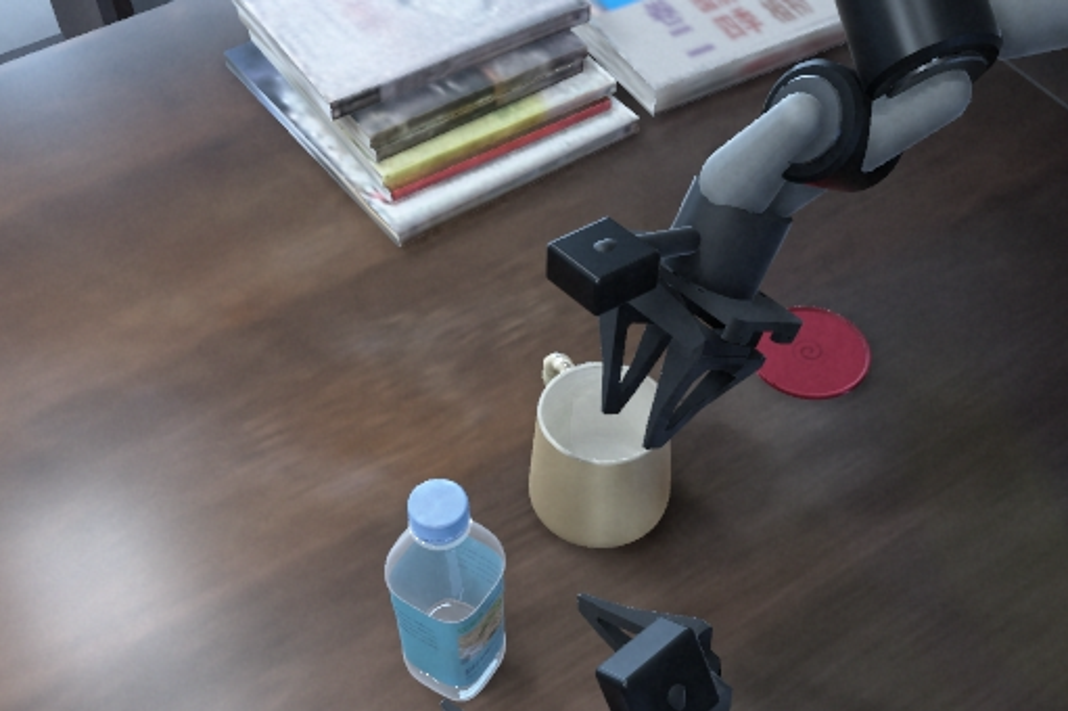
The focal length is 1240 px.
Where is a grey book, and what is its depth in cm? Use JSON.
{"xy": [492, 78], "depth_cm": 99.3}
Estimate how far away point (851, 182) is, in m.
0.613
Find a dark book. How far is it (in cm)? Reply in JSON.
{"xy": [425, 132], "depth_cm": 97.9}
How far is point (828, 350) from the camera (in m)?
0.897
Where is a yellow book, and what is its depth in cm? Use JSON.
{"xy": [550, 103], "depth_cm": 101.3}
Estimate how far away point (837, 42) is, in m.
1.107
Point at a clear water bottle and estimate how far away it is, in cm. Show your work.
Position in the image: (446, 603)
Edges: (395, 609), (503, 609)
Apparent size = 503 − 395 = 108 px
Actual size ≈ 6.1 cm
Depth = focal length × actual size ÷ apparent size = 1240 × 6.1 ÷ 108 = 70.0 cm
